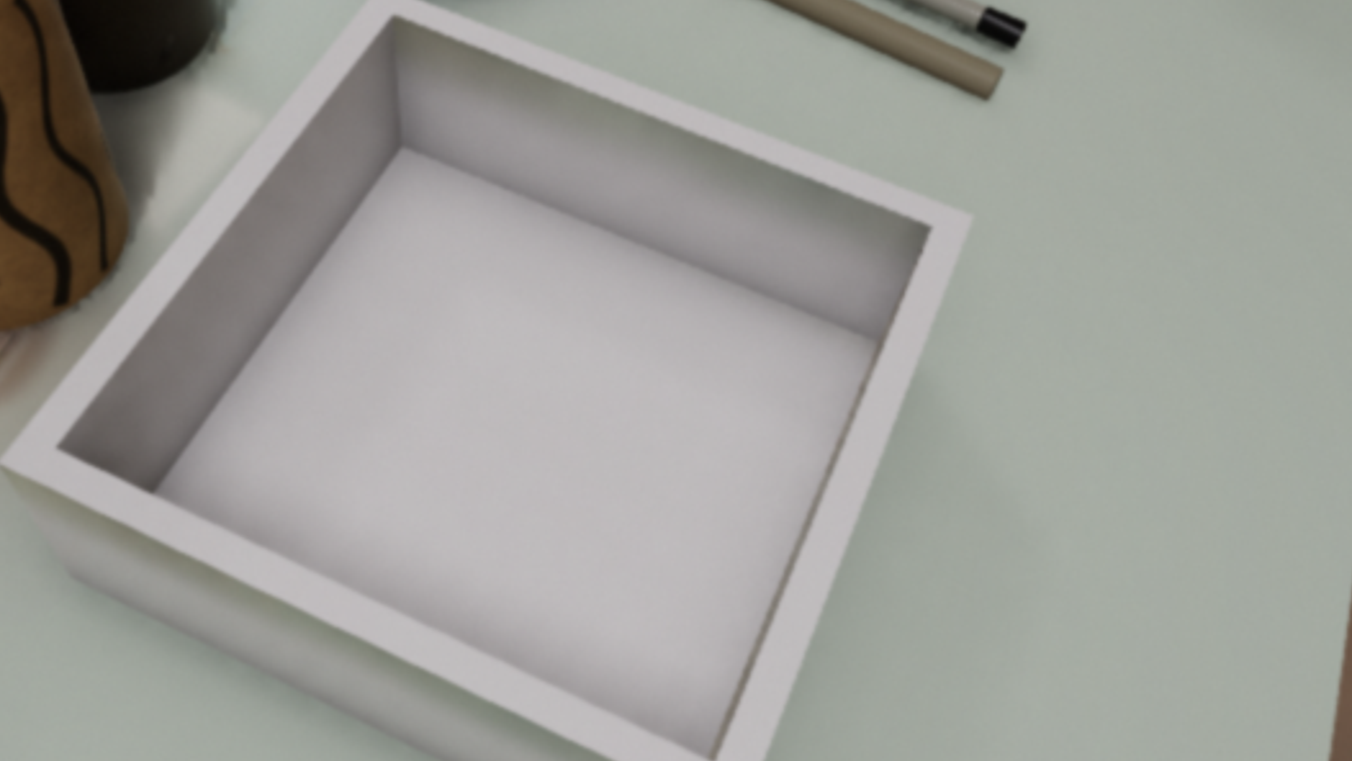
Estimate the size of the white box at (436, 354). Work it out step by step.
Actual size ≈ 16.3 cm
Opposite edges: (183, 229), (842, 555)
Size in pixels = √((842 − 183)² + (555 − 229)²) = 735 px
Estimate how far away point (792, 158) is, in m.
0.330
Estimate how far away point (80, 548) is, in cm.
29.7
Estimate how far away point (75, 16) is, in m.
0.373
